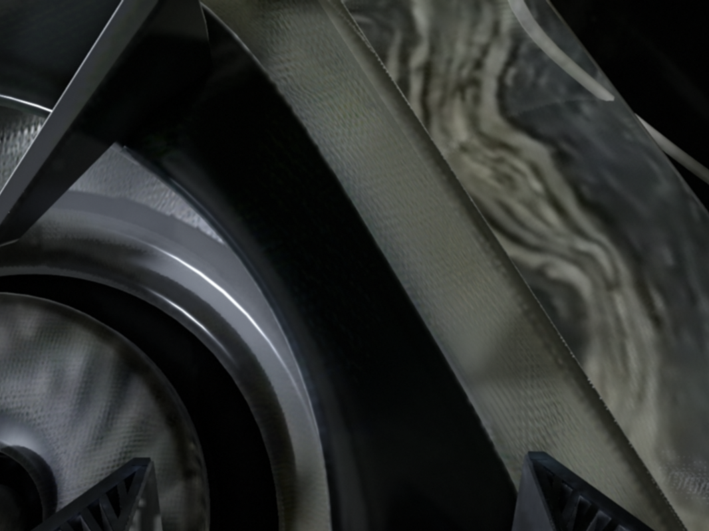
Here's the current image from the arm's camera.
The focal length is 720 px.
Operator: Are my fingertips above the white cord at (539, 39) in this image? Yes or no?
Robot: no
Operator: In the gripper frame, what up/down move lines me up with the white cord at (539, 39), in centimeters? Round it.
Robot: up 4
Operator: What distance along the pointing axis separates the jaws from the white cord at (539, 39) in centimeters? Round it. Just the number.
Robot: 25
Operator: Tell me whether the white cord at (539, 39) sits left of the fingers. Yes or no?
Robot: no
